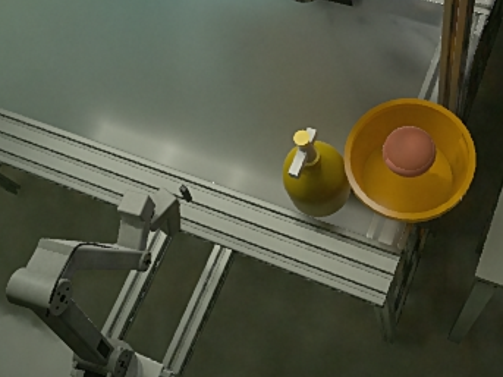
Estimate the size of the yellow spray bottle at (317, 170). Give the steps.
Real span ≈ 9.6 cm
Opposite edges: (290, 198), (337, 151)
Span in pixels = √((337 - 290)² + (198 - 151)²) = 66 px
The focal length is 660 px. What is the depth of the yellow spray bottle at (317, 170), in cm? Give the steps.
Depth = focal length · real span / span in pixels = 660 · 9.6 / 66 = 96.0 cm
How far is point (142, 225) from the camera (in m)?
0.843
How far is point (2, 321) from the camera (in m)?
1.830
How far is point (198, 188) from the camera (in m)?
1.073
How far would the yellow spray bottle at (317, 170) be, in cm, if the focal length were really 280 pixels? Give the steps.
Depth = focal length · real span / span in pixels = 280 · 9.6 / 66 = 40.7 cm
